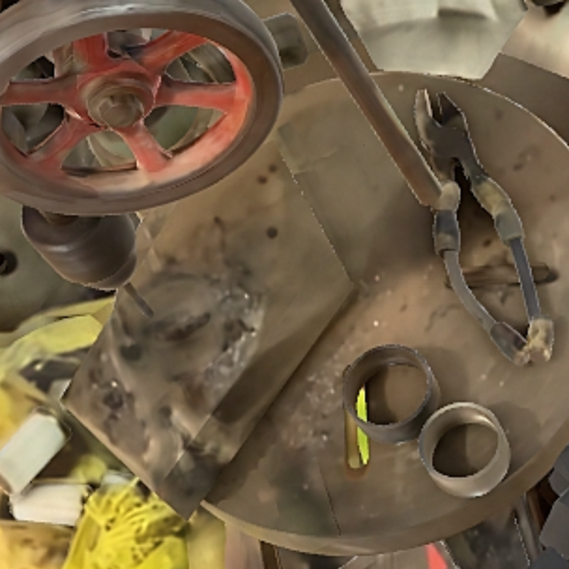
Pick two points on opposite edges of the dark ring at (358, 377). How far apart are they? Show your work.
True span ≈ 6.2 cm
Opposite edges: (358, 426), (424, 360)
Span in the image = sqrt((424 - 358)^2 + (426 - 360)^2) = 93 px
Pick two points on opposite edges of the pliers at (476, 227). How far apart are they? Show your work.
True span ≈ 5.9 cm
Opposite edges: (434, 240), (516, 215)
Span in the image = sqrt((516 - 434)^2 + (240 - 215)^2) = 86 px
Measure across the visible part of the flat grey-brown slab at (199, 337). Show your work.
True span ≈ 21.7 cm
Opposite edges: (116, 456), (302, 193)
Span in the image = sqrt((302 - 116)^2 + (456 - 193)^2) = 322 px
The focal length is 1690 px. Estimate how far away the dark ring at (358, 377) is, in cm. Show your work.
Distance from the camera = focal length * true span / span in the image = 1690 * 6.2 / 93 = 112.7 cm
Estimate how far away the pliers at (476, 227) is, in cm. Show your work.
Distance from the camera = focal length * true span / span in the image = 1690 * 5.9 / 86 = 115.9 cm
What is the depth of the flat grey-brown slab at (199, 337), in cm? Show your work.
Distance from the camera = focal length * true span / span in the image = 1690 * 21.7 / 322 = 113.9 cm
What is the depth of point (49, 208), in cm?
75.0
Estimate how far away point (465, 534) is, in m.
1.64
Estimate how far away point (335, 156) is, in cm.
122.8
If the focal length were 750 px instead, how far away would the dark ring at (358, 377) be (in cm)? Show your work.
Distance from the camera = focal length * true span / span in the image = 750 * 6.2 / 93 = 50.0 cm
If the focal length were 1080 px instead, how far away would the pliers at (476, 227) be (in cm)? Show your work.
Distance from the camera = focal length * true span / span in the image = 1080 * 5.9 / 86 = 74.1 cm
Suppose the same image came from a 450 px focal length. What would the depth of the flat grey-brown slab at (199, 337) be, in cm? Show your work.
Distance from the camera = focal length * true span / span in the image = 450 * 21.7 / 322 = 30.3 cm
